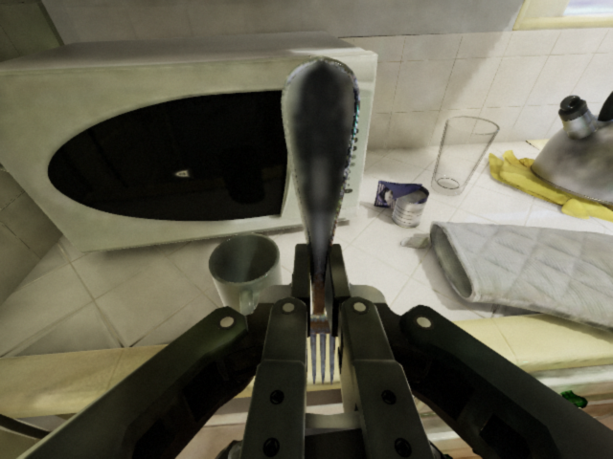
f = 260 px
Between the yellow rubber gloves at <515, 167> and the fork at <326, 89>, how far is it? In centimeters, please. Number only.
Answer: 72.9
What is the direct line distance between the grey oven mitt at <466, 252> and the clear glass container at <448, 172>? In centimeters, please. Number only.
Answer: 21.8
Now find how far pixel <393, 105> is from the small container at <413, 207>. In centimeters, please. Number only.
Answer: 33.5
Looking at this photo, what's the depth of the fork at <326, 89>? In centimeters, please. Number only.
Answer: 7.5
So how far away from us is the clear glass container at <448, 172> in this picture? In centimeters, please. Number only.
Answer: 51.1
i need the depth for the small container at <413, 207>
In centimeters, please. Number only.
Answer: 44.3
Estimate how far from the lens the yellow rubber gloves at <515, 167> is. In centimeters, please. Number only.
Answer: 61.1
